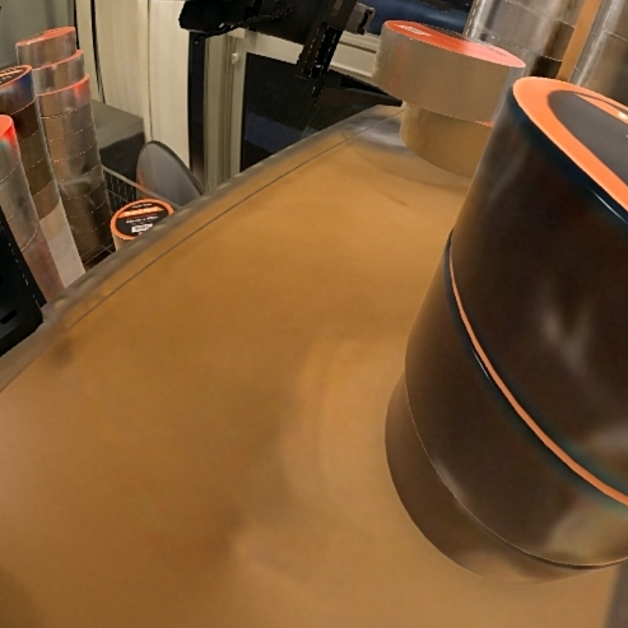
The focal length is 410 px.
(1) is the silver tape roll located at (447, 89) further away than 400 mm from cam
Solution: No.
(2) The spot at (618, 273) is how far from the camera, in millimeters? Leave out the unit.
Solution: 46
(3) How far is the spot at (562, 260) from me, looking through this camera, in millimeters? Leave out the unit.
Solution: 56
(4) depth from camera for the spot at (610, 119)
Use millimeters. Leave out the unit.
Solution: 80
(5) What's the depth of the spot at (461, 78) in this frame, in millimeters? Leave out the unit.
Solution: 247
(6) Calculate the distance from the silver tape roll located at (447, 89) to the spot at (57, 221). Use millimeters. Leave out the unit.
Solution: 722
(7) depth from camera for the spot at (505, 566)
Use millimeters. Leave out the unit.
Solution: 105
